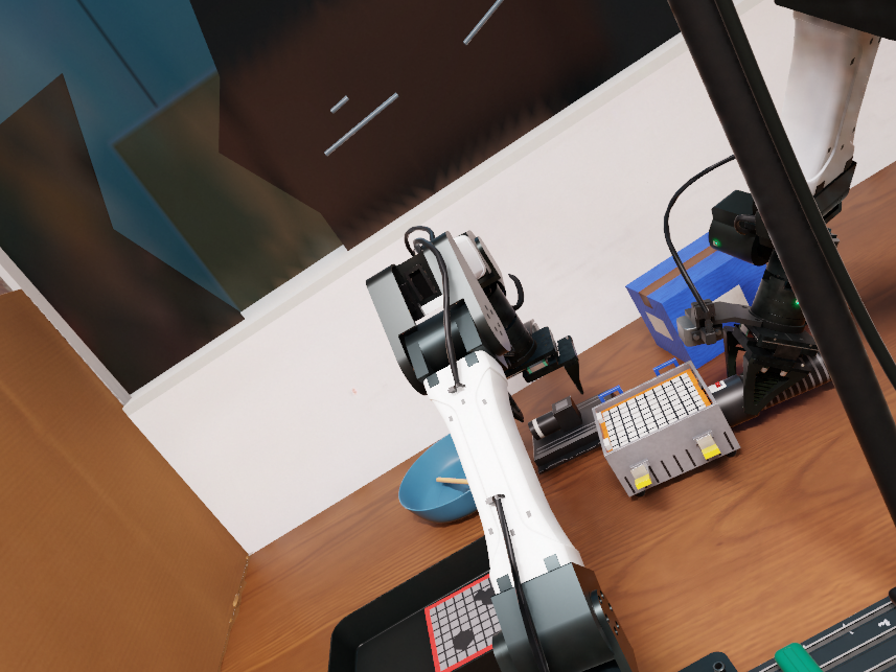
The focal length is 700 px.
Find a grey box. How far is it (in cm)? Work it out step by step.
Position in the image: (699, 432)
Opposite edges: (604, 455), (715, 401)
Size in the image = sqrt((715 - 604)^2 + (455 - 401)^2) = 123 px
Real size ≈ 13.6 cm
Depth = focal length * real size / size in the image = 700 * 13.6 / 123 = 77.4 cm
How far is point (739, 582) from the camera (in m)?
0.650
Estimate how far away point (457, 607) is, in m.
0.811
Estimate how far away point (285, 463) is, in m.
1.271
